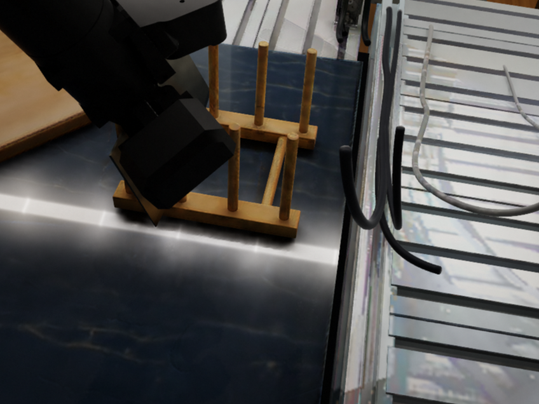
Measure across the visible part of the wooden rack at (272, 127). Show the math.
Physical size ≈ 16.0 cm
Edge pixels: (228, 227), (266, 42)
Apparent size = √((266 - 228)² + (227 - 42)²) = 189 px
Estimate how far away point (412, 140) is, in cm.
56.2
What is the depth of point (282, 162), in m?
0.587
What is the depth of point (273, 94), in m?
0.670
